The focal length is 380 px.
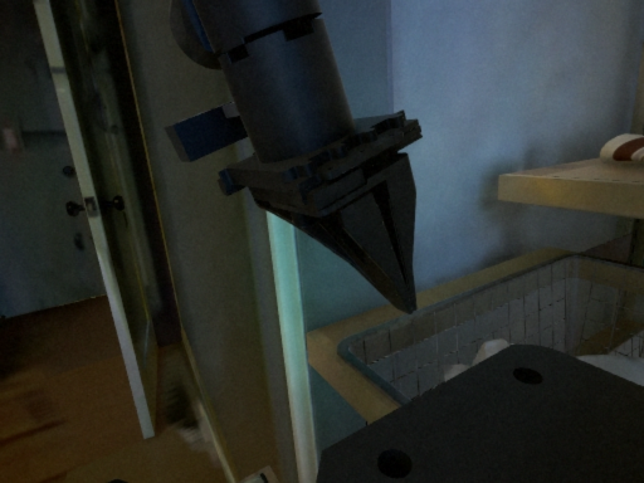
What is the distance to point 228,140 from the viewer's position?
26.0 cm

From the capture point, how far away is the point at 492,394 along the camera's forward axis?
81 millimetres

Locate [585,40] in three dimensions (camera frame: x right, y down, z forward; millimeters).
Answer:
(425, -323, 612)

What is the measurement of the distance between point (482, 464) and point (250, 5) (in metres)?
0.176

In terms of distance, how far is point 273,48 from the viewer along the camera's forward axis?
16.6 centimetres

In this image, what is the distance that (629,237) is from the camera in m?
0.744

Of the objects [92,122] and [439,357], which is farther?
[92,122]

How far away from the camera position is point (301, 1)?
16.6cm

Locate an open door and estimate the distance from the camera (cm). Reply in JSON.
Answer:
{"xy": [116, 238], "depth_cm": 149.5}

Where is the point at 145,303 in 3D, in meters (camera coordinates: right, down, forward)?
(-0.901, 0.317, 1.934)

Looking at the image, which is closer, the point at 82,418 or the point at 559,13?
the point at 559,13

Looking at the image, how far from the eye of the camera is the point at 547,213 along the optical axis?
660mm

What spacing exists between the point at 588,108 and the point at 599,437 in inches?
30.08

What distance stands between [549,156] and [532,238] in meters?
0.138

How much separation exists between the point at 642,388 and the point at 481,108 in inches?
20.22

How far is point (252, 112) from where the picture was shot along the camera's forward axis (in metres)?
0.184

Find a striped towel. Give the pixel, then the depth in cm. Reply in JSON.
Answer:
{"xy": [632, 149], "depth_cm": 46.9}

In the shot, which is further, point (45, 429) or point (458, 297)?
point (45, 429)

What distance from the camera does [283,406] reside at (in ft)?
1.784
